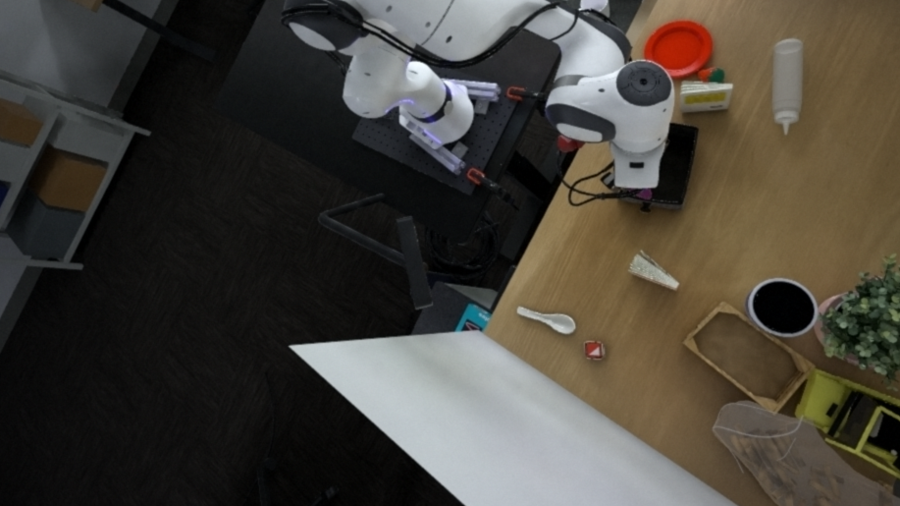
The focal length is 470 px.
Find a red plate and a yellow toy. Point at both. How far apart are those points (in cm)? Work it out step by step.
Red plate: pixel (678, 61), depth ~ 106.0 cm
Yellow toy: pixel (830, 407), depth ~ 76.3 cm
Offset across the image ~ 65.1 cm
Depth offset = 106.0 - 76.3 = 29.7 cm
Total distance = sqrt(offset across the image**2 + depth offset**2) = sqrt(65.1**2 + 29.7**2) = 71.6 cm
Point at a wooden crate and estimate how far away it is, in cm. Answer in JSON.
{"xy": [719, 345], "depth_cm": 91.1}
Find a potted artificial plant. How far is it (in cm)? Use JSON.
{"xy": [861, 318], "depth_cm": 71.7}
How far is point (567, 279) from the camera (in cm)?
106.2
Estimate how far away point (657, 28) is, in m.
1.101
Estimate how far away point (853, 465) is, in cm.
79.8
